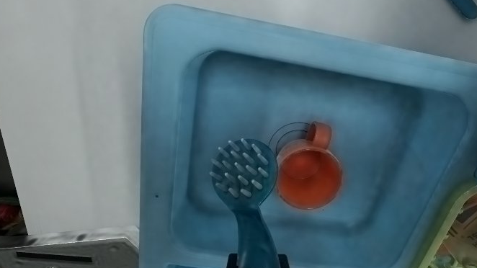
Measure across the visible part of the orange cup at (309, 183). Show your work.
Real span ≈ 6.2 cm
Edge pixels: (298, 139), (316, 208)
Span in the image = √((316 - 298)² + (208 - 139)²) = 71 px
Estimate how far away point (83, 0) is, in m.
0.221
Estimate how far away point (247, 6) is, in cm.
22.4
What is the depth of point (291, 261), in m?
0.207
